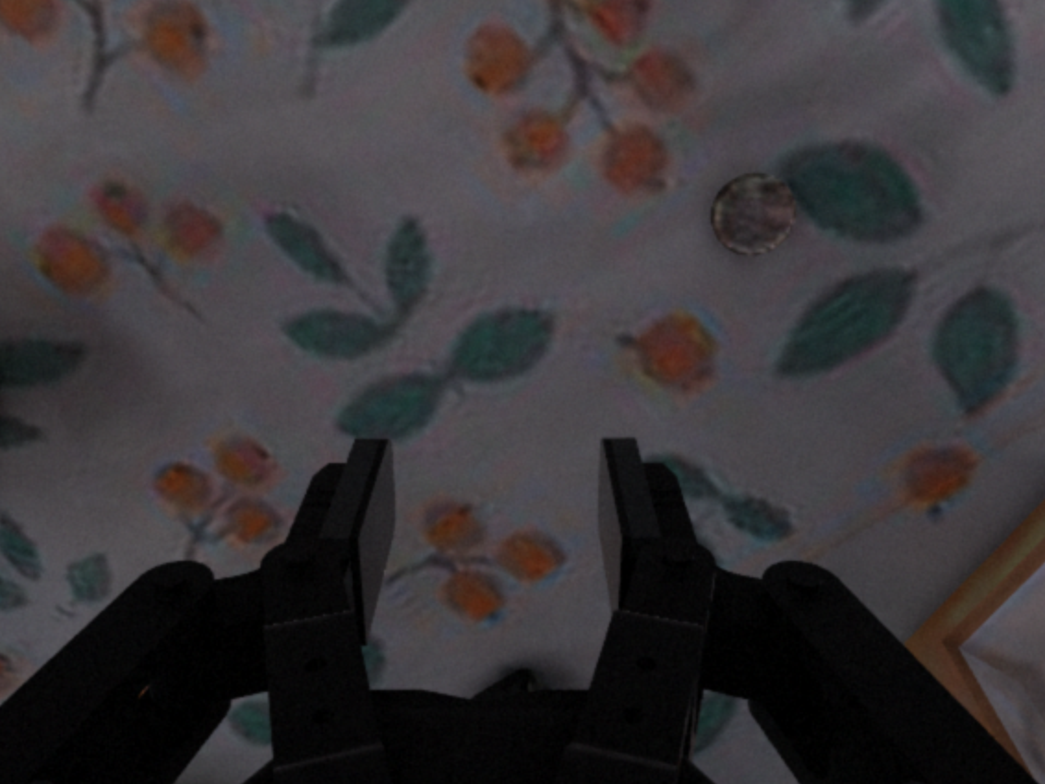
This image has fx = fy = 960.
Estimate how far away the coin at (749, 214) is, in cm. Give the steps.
Real size ≈ 2.5 cm
Edges: (711, 214), (795, 214)
Size in pixels = 795 − 711 = 84 px
Depth = focal length × real size ÷ size in pixels = 960 × 2.5 ÷ 84 = 28.6 cm
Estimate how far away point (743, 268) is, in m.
0.292
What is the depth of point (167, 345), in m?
0.307
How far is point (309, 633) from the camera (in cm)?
12.7
